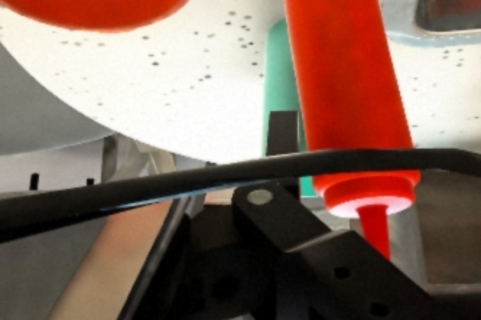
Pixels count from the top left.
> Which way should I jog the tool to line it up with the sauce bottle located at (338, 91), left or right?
Left.
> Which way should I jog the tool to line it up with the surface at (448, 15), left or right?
Right.
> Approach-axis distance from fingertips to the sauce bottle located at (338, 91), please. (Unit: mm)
Roughly 37 mm.
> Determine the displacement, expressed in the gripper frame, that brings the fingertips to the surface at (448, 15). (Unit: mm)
Right: 36 mm, down: 14 mm, forward: 130 mm.
